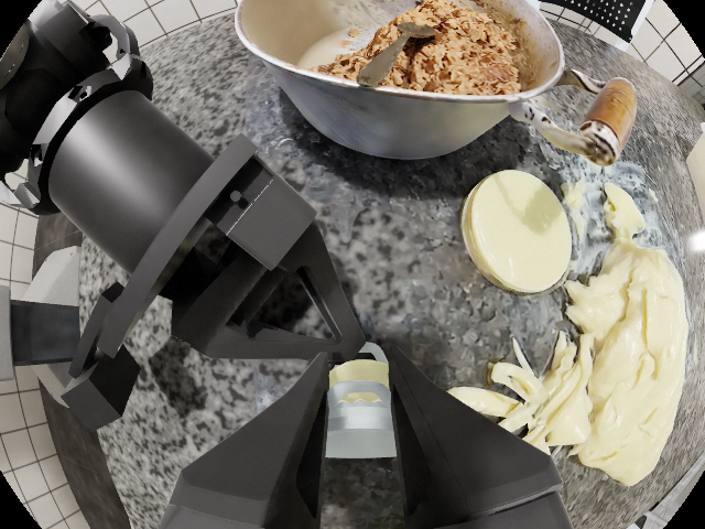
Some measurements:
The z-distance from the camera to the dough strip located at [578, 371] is 12.0 cm.
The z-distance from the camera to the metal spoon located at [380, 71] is 8.6 cm.
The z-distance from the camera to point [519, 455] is 3.6 cm.
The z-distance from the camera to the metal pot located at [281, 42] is 14.8 cm.
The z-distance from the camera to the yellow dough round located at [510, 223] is 14.2 cm.
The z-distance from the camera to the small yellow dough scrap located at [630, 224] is 14.4 cm.
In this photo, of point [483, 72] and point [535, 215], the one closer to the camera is point [483, 72].
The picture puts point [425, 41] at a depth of 13.4 cm.
